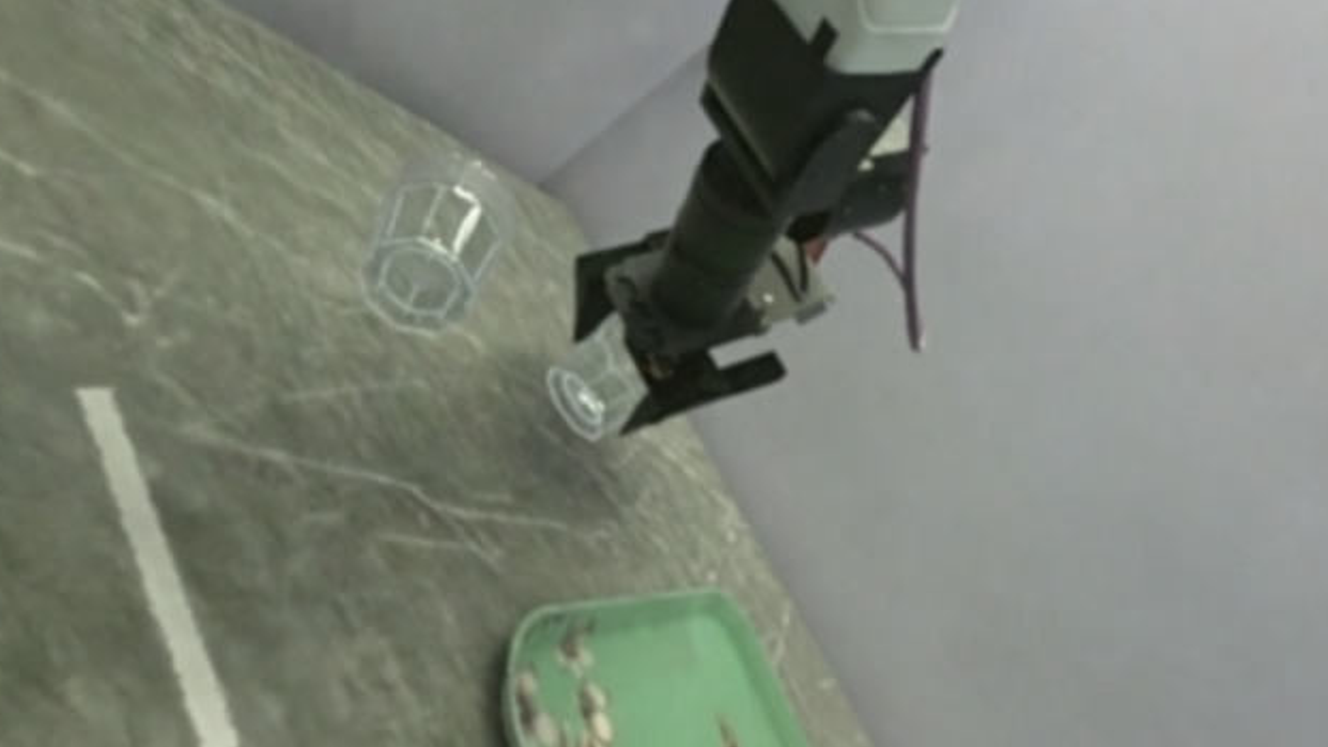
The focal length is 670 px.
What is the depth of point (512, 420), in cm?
44.5
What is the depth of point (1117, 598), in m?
0.615
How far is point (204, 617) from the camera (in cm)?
21.4
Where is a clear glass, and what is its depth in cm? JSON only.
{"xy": [445, 236], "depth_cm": 36.6}
